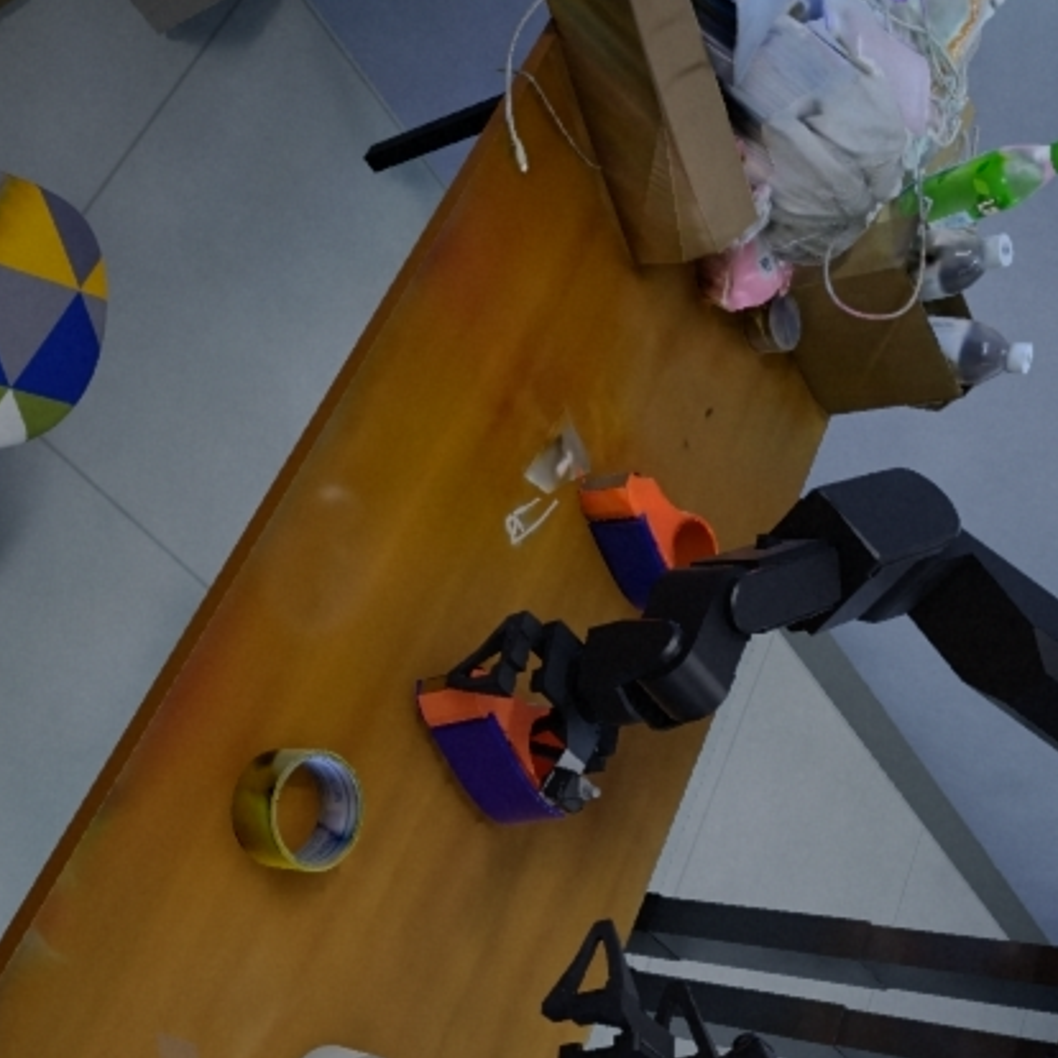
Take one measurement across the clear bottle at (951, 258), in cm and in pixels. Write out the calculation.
True size: about 6.4 cm
Opposite edges: (951, 228), (951, 295)
Apparent size = 295 - 228 = 67 px
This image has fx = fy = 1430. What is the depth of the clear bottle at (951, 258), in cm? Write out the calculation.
Distance = focal length * true size / apparent size = 1430 * 6.4 / 67 = 136.6 cm
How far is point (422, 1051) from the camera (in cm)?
116.0
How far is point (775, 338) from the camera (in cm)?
147.5
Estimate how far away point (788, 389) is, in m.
1.559
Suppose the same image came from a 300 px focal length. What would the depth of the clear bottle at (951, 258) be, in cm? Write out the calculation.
Distance = focal length * true size / apparent size = 300 * 6.4 / 67 = 28.7 cm
